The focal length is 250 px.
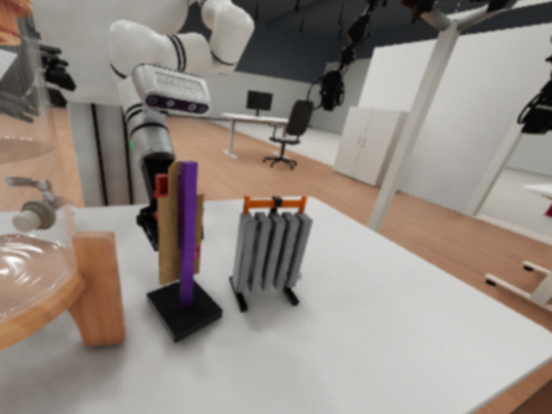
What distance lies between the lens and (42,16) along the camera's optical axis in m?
0.402

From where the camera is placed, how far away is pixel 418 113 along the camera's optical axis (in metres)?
1.216

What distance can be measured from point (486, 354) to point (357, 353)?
179 mm

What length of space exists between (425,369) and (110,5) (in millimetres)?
776

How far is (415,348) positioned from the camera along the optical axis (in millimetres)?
352

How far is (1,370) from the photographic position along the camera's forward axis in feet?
0.626

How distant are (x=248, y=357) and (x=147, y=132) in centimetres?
31.8

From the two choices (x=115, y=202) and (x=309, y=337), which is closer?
(x=309, y=337)

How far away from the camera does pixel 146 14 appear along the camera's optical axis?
487 mm

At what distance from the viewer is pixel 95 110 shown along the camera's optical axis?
62.7cm

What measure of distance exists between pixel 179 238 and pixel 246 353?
0.156m

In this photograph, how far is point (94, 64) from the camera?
18.45 inches

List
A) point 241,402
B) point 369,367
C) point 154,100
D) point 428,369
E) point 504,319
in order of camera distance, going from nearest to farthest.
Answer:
point 241,402 < point 154,100 < point 369,367 < point 428,369 < point 504,319

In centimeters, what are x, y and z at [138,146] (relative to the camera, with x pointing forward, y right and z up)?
(32.2, -19.6, 8.2)

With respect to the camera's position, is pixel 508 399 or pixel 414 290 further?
pixel 508 399

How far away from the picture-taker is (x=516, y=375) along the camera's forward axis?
34.9 cm

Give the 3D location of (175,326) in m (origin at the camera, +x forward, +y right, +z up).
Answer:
(0.271, -0.125, -0.144)
